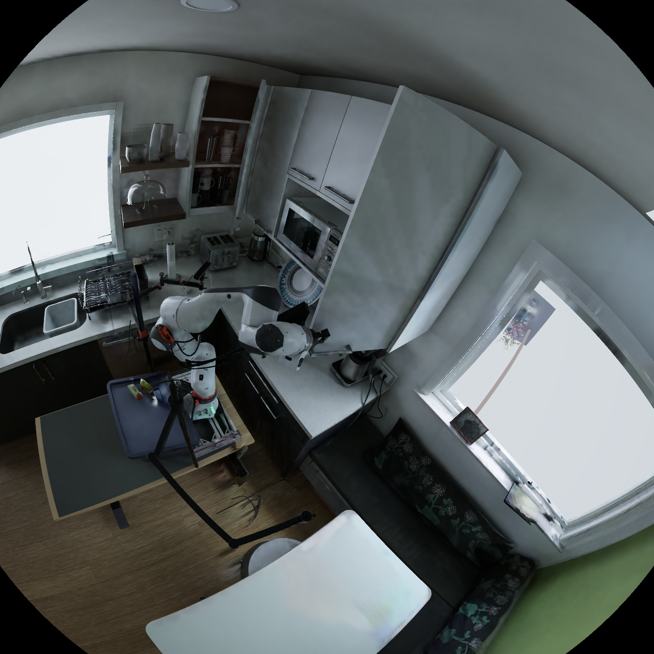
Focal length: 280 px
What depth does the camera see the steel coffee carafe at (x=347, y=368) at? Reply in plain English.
It's roughly 158 centimetres from the lens.
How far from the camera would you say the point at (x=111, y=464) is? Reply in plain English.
Looks like 97 centimetres.
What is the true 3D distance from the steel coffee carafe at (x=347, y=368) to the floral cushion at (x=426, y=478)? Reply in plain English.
It comes to 86 centimetres.
